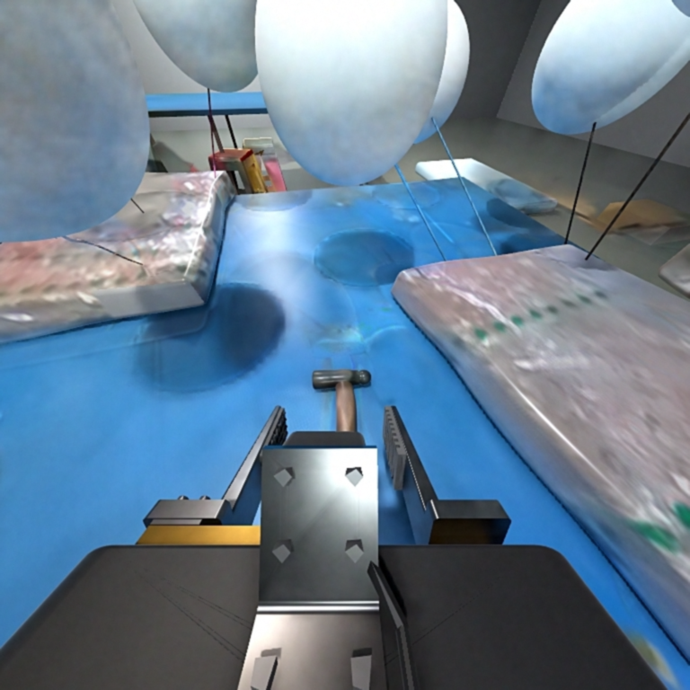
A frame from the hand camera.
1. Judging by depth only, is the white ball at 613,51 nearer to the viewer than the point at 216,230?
yes
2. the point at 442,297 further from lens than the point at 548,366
yes
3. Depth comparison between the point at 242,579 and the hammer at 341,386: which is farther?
hammer at 341,386
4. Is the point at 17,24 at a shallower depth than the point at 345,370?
yes
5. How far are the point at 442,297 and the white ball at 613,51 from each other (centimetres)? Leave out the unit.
40.0
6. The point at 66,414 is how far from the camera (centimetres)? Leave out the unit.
26.3
